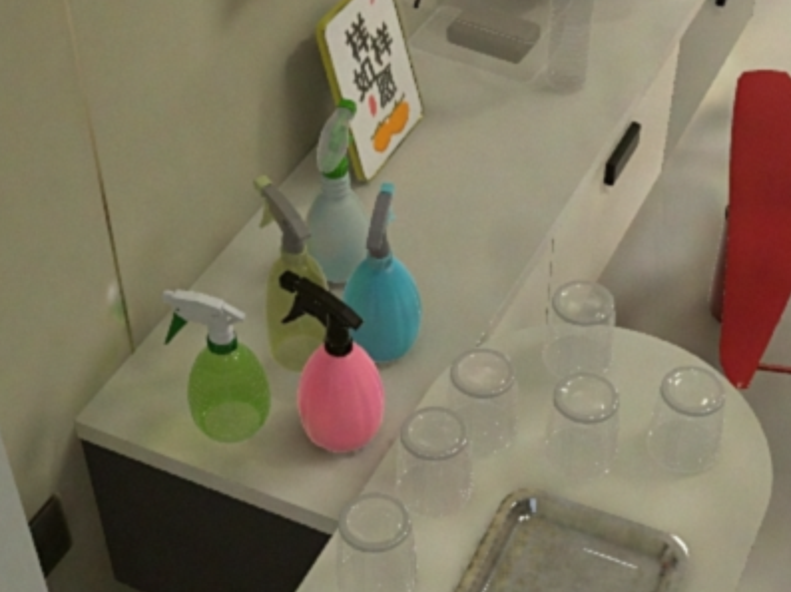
### Quick one: is the clear glass at (580,415) under 0.06 m wide? Yes or no?
No.

### In the real world, how long is the clear glass at (580,415)?
0.12 m.

### Please tell me whether the clear glass at (580,415) or the clear container is farther from the camera.
The clear container.

### Straight-line distance, the clear container at (497,40) to the clear glass at (580,415)?
0.75 m.

